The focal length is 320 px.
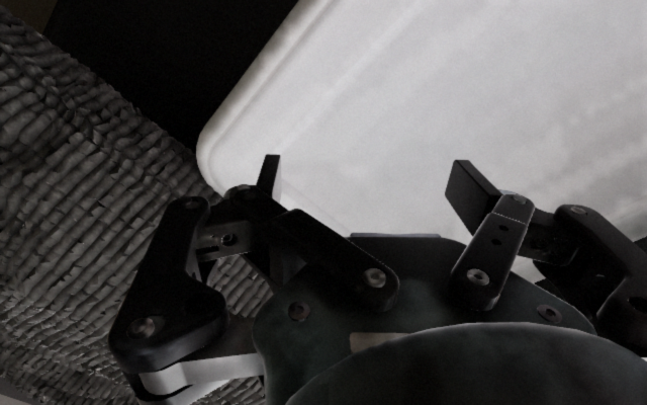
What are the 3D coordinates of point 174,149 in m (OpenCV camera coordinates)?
(-0.144, -0.051, 0.309)

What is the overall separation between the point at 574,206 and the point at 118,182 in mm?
316

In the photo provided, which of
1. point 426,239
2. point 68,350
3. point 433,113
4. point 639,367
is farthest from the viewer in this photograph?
point 68,350

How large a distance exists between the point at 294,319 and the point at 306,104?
213 millimetres

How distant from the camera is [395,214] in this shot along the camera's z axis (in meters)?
0.350

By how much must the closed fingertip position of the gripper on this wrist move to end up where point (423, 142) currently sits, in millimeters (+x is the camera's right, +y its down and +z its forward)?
(72, -35, 125)

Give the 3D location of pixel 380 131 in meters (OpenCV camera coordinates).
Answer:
(0.051, -0.064, 0.287)

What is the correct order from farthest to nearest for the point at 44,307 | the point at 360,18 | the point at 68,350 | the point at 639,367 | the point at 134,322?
the point at 68,350 → the point at 44,307 → the point at 360,18 → the point at 134,322 → the point at 639,367

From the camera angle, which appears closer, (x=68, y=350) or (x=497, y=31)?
(x=497, y=31)

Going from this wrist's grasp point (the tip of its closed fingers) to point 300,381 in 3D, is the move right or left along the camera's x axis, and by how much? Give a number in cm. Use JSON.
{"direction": "left", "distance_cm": 2.5}

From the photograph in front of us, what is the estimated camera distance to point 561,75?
0.847 feet

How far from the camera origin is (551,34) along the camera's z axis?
23.7 cm

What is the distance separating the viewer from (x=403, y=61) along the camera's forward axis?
245 millimetres

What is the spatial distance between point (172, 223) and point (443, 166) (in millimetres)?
277

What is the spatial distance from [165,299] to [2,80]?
29.9cm

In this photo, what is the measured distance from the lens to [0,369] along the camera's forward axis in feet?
1.558

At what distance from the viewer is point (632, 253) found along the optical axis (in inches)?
3.75

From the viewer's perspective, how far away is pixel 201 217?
102 mm

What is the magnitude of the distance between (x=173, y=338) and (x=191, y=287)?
13 millimetres

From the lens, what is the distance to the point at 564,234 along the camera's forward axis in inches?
4.49

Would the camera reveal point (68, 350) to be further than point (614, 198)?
Yes

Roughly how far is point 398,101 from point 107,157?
254 mm

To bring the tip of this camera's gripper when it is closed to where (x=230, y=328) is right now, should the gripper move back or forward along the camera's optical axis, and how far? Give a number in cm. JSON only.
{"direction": "back", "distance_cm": 9.5}

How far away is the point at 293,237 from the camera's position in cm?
8.9

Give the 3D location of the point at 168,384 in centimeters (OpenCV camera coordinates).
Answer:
(-3.4, 4.0, 7.1)

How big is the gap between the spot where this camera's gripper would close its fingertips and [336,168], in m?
0.142

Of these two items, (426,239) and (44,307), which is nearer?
(426,239)
